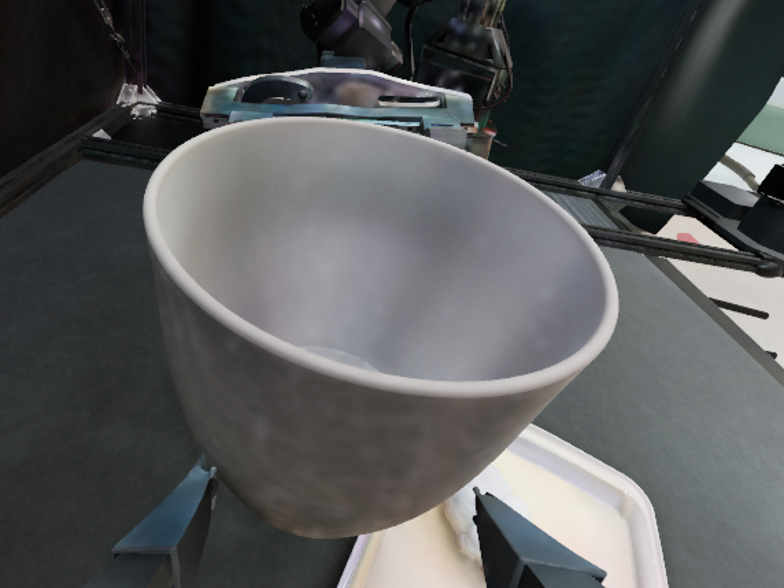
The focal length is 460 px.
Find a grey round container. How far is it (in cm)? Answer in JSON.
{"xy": [387, 246], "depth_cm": 20.1}
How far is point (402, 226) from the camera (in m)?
0.20
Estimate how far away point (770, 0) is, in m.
0.72
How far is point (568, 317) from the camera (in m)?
0.13
